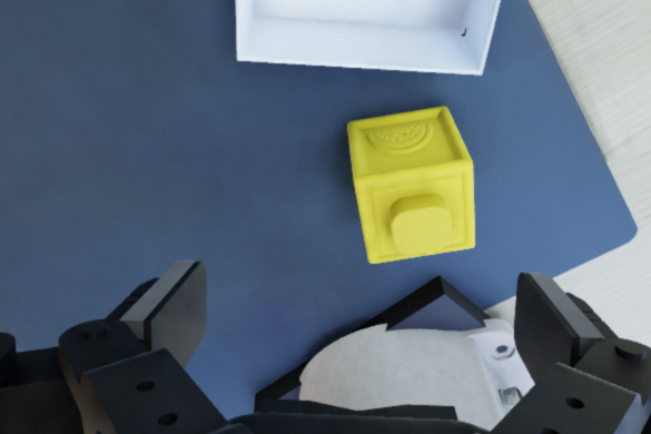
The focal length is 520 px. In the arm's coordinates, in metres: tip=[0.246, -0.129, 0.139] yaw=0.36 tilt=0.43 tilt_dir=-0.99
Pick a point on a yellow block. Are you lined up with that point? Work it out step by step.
Yellow block: pixel (417, 208)
Going straight down, the gripper lands at: (339, 90)
Offset right in the picture ≈ 0.031 m
Offset up in the picture ≈ -0.026 m
Picture right, in the arm's axes = (cos(yaw), sin(yaw)) = (cos(0.36), sin(0.36)) = (0.936, 0.352)
Picture up, in the arm's axes = (-sin(yaw), cos(yaw)) = (-0.352, 0.936)
Move = offset right * picture right + offset up * picture up = 0.031 * (0.936, 0.352) + (-0.026) * (-0.352, 0.936) = (0.038, -0.013) m
Target = tip + move = (0.246, -0.129) + (0.038, -0.013) = (0.284, -0.142) m
Length of the move = sqrt(0.038^2 + (-0.013)^2) = 0.040 m
Lined up (within 0.02 m)? 0.040 >= 0.02, so no
